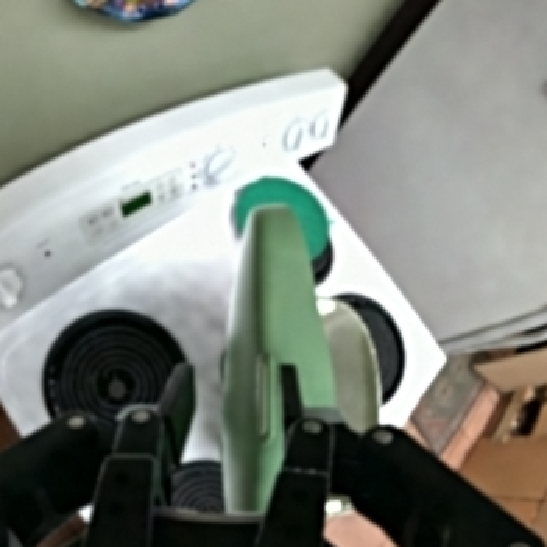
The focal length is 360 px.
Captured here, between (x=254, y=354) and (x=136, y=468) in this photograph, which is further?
(x=254, y=354)

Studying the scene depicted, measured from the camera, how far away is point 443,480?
6.5 centimetres

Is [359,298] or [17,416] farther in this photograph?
[359,298]

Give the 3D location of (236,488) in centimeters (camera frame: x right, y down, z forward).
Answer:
(-2.0, 11.4, 16.5)

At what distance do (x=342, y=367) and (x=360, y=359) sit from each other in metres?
0.046

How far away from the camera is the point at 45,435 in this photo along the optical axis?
0.076 metres

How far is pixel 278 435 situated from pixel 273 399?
0.017m

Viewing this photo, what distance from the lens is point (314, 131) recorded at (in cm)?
60.3

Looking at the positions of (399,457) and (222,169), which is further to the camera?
(222,169)

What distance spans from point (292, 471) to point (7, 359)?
0.584 meters

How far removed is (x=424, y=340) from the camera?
0.747 meters

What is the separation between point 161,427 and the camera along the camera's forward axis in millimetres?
88

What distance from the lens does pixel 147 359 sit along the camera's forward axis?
1.748 feet

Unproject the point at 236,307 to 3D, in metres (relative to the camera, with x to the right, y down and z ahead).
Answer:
(-0.022, 0.020, 0.212)

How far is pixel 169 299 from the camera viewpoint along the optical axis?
58.6 centimetres

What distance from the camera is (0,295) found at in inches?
12.33

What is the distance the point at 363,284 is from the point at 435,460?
68.6 cm
